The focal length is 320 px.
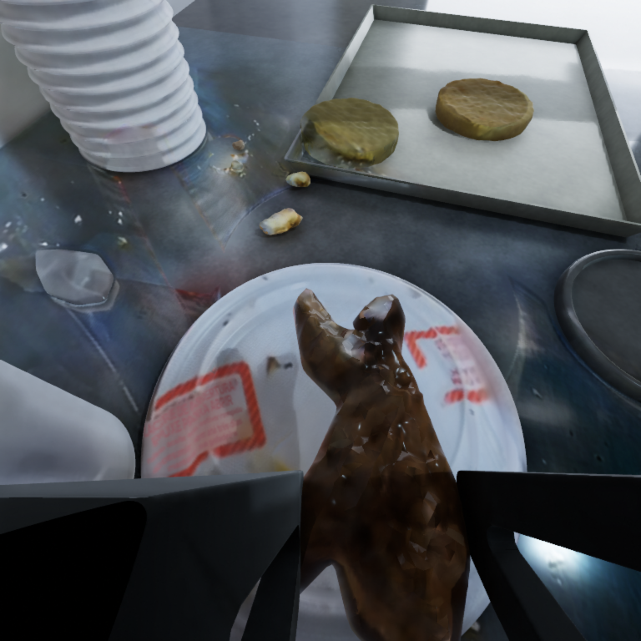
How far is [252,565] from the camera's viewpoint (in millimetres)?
30

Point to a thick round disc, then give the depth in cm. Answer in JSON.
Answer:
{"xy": [351, 134], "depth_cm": 24.9}

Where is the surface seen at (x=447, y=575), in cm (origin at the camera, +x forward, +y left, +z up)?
(6.6, -2.6, -5.3)

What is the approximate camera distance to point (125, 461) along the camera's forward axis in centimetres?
13.2

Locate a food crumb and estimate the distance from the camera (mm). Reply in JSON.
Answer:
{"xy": [277, 223], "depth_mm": 208}

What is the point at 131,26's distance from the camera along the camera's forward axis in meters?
0.19

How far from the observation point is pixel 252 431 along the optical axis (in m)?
0.15

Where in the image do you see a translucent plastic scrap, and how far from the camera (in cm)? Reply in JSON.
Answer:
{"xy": [67, 267], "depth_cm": 19.1}

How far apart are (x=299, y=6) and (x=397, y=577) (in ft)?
1.97

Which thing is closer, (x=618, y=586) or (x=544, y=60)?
(x=618, y=586)

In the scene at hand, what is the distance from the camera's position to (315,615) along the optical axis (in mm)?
112

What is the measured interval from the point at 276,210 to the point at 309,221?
0.084 feet

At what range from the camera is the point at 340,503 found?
0.07 metres

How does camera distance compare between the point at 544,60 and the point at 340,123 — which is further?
the point at 544,60

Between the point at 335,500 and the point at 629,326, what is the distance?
205 mm

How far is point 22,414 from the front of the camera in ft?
0.29

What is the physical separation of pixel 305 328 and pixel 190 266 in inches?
5.23

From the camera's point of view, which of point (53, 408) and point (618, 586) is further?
point (618, 586)

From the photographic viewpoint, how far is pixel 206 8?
1.387ft

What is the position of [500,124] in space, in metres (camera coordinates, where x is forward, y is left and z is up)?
(0.260, -0.146, 0.159)

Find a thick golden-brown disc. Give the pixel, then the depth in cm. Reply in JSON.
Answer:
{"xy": [505, 109], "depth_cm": 27.1}
